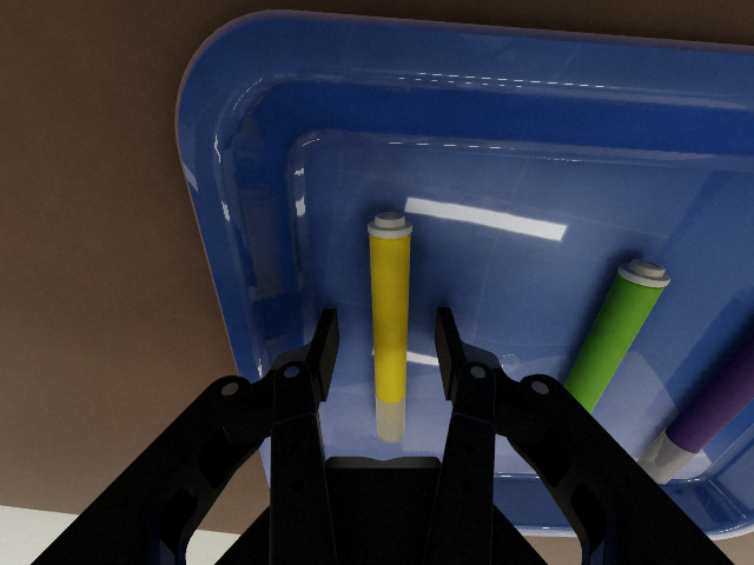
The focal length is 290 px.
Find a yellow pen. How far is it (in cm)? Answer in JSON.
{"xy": [395, 339], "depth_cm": 12.8}
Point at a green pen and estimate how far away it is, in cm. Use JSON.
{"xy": [646, 281], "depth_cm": 11.3}
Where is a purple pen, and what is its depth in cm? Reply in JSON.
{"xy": [699, 419], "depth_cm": 15.9}
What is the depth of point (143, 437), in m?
0.19
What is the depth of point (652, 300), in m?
0.12
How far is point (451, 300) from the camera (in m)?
0.14
